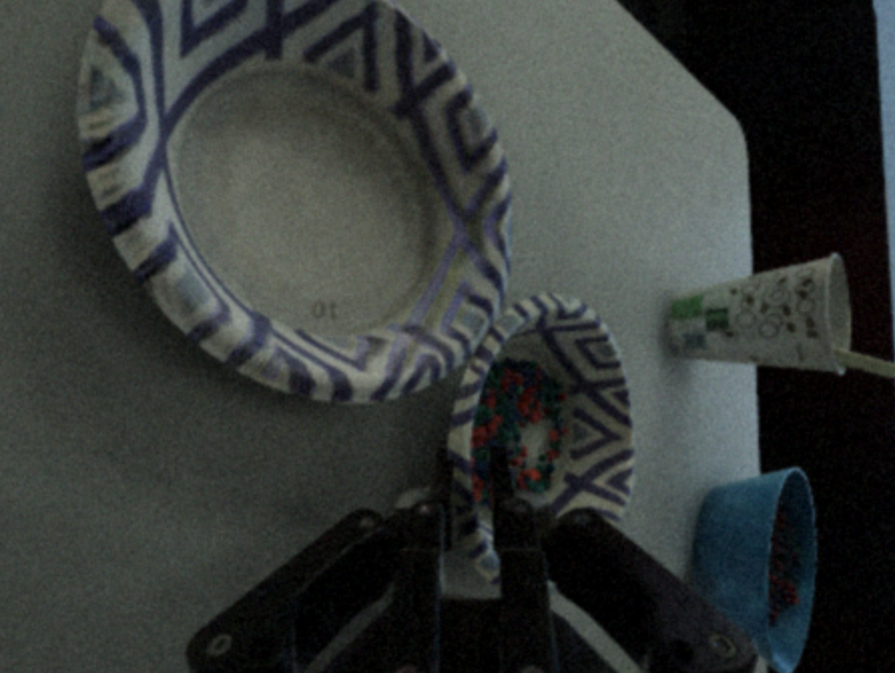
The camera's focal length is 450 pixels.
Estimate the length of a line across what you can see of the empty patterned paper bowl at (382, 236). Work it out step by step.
Actual size ≈ 14.6 cm
Edges: (86, 175), (509, 175)
Size in pixels = 509 - 86 = 423 px
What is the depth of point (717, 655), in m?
0.099
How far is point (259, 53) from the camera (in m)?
0.154
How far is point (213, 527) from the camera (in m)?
0.150
